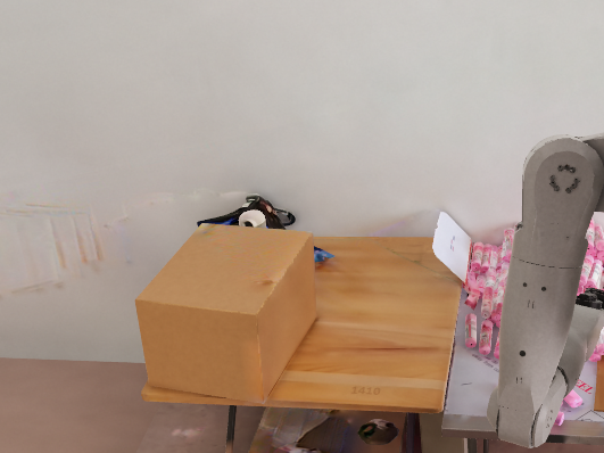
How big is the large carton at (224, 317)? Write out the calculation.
Actual size ~ 45.9 cm
Endpoints: (218, 397), (232, 225)
Size in the image = sqrt((232 - 218)**2 + (397 - 225)**2) = 173 px
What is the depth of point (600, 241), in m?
2.564
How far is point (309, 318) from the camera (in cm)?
247.9
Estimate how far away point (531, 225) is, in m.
1.481
